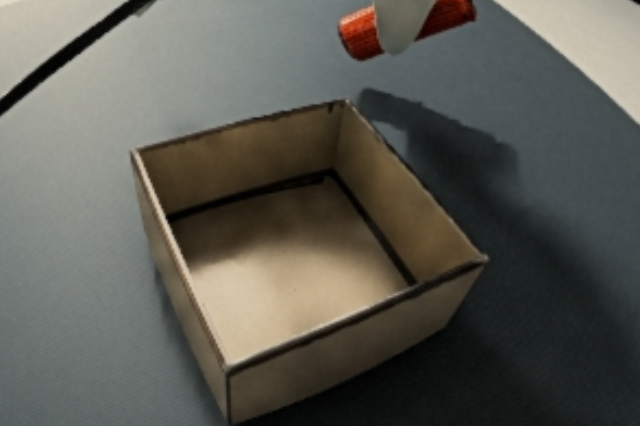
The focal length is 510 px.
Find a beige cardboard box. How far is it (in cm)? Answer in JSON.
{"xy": [249, 233], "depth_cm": 14.1}
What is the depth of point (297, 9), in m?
0.241
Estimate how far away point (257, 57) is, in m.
0.207
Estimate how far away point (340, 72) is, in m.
0.209
